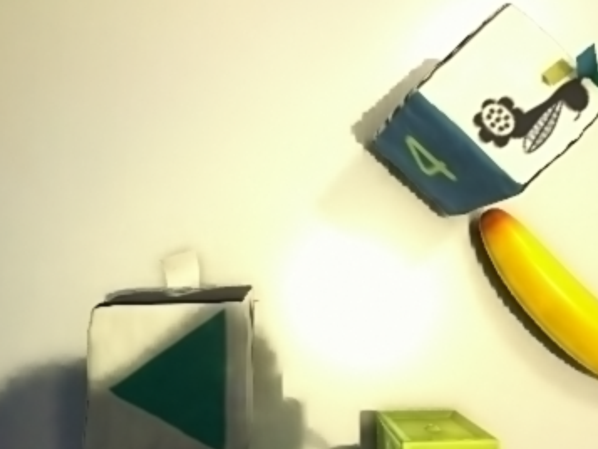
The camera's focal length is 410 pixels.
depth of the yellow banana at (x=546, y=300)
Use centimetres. 26.5
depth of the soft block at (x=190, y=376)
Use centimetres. 19.2
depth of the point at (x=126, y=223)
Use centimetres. 27.9
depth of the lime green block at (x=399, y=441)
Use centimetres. 22.8
